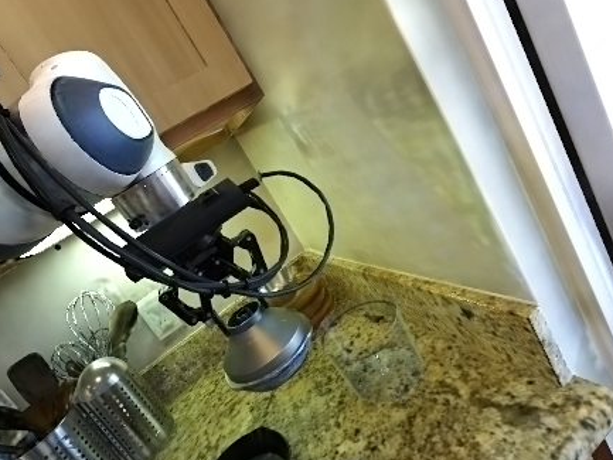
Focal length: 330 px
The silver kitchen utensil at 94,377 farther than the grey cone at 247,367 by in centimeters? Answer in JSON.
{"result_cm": 11.4}
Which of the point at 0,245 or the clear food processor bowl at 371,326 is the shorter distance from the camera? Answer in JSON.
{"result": "point at 0,245"}
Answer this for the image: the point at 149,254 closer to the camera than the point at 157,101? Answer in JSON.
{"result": true}
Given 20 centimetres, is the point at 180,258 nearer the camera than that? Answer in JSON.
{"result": false}
